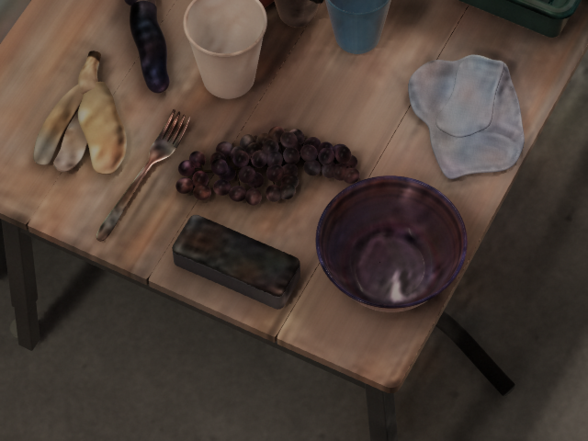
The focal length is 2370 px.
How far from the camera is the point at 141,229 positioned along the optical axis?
255.9 centimetres

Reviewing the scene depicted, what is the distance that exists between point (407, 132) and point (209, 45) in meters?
0.243

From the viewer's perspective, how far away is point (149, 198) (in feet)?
8.460

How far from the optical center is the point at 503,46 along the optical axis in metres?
2.675

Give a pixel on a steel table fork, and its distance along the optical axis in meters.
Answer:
[160, 150], 2.605 meters

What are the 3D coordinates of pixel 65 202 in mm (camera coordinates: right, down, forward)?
(-248, -19, 2578)

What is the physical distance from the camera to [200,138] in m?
2.618

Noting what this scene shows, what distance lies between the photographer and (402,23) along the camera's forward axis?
8.837 feet

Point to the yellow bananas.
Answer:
[103,141]

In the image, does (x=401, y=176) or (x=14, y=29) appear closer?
(x=401, y=176)

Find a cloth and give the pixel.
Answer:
(460, 130)

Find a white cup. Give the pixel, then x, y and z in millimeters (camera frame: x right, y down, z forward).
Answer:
(231,64), at (-68, -169, 2564)

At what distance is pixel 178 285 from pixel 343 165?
22.5 centimetres

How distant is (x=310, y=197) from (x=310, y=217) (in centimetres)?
2.6

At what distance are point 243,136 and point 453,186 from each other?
236 mm

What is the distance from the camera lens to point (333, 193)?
2.579 metres

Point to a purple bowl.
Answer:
[415,229]

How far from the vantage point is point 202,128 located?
2.625 meters

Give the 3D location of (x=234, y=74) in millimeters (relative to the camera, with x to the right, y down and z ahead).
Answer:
(-65, -159, 2588)

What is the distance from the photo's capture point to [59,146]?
8.579ft

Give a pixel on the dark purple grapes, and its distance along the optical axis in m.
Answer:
[276,173], 2.557 m
